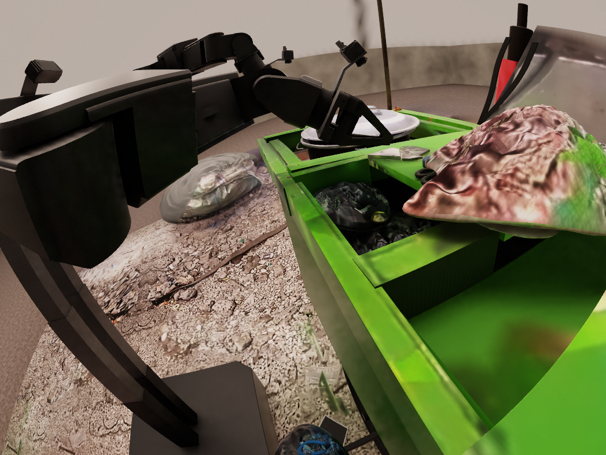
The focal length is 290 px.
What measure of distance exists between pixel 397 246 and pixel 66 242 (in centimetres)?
23.6

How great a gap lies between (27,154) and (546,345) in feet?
1.173

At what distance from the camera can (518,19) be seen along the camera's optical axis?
380 millimetres

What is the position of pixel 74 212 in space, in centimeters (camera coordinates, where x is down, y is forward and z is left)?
(-0.8, 13.9, 13.8)

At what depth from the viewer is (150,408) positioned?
67.8cm

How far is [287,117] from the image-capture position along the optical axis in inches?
13.40

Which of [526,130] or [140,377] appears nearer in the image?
[526,130]

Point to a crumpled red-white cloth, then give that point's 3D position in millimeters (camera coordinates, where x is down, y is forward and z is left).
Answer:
(517,154), at (-60, 190, -177)

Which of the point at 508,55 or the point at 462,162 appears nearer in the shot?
the point at 462,162

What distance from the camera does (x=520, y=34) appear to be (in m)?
0.386

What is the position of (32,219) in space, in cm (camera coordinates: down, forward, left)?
(-0.3, 11.5, 15.5)

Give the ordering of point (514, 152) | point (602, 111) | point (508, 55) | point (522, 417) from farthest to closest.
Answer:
point (508, 55) > point (602, 111) > point (514, 152) > point (522, 417)

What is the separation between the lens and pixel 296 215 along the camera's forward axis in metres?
0.346

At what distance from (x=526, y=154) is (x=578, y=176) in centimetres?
5.1

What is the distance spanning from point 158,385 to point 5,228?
34.39 inches

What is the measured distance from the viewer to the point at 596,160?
0.532 ft

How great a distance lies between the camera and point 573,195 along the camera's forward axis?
0.498ft

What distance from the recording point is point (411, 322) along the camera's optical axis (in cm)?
21.2
